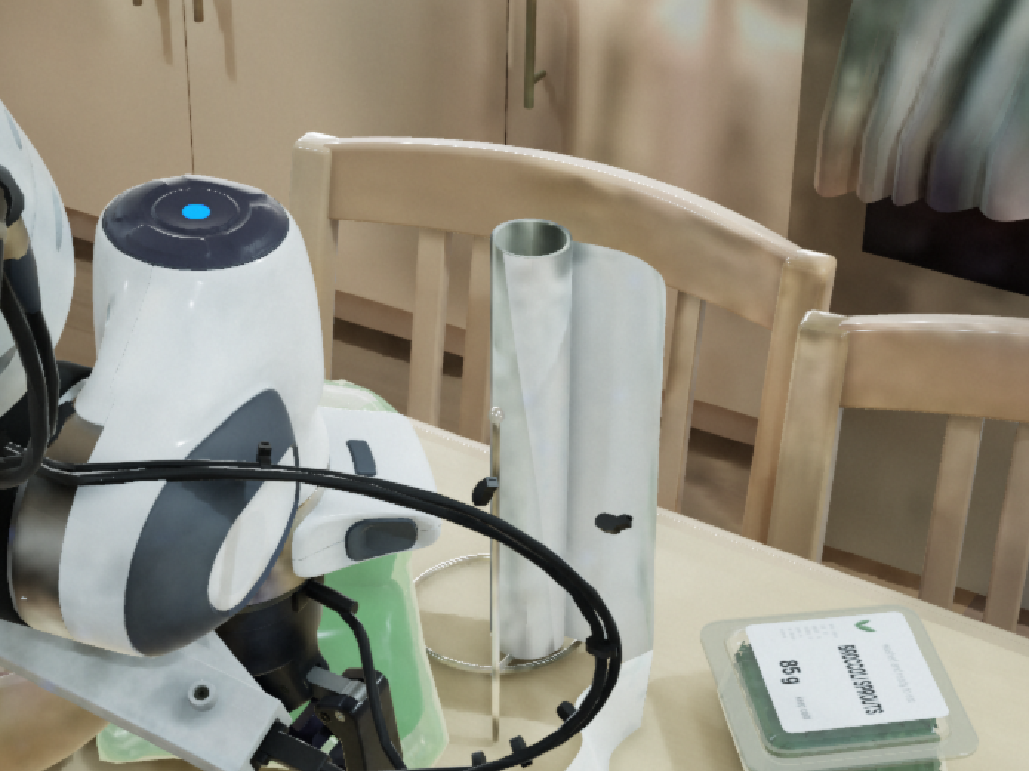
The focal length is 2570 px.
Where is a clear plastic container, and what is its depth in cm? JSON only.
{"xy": [887, 725], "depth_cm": 142.5}
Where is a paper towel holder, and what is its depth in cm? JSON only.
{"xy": [495, 635], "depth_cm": 144.2}
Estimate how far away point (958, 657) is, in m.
1.559
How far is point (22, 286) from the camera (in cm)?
63.4
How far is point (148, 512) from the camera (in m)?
0.910
